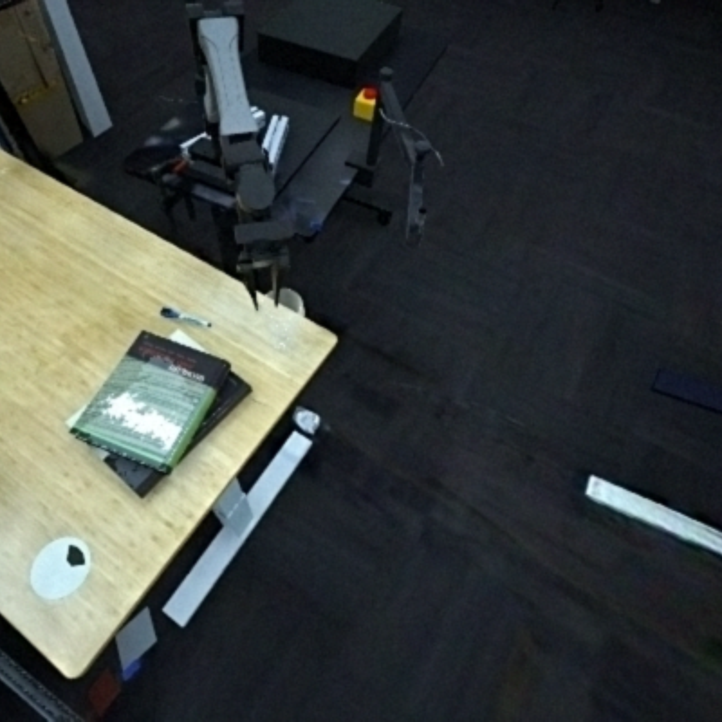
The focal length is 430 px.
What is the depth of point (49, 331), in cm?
95.3
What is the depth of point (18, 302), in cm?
99.0
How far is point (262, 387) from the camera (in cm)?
90.2
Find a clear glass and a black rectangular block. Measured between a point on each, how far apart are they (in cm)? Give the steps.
Clear glass: at (286, 329), depth: about 85.2 cm
Black rectangular block: at (327, 56), depth: about 137.6 cm
Offset across the image: about 91.0 cm
Depth offset = 137.6 - 85.2 = 52.4 cm
Straight-line distance = sqrt(offset across the image^2 + depth offset^2) = sqrt(91.0^2 + 52.4^2) = 105.0 cm
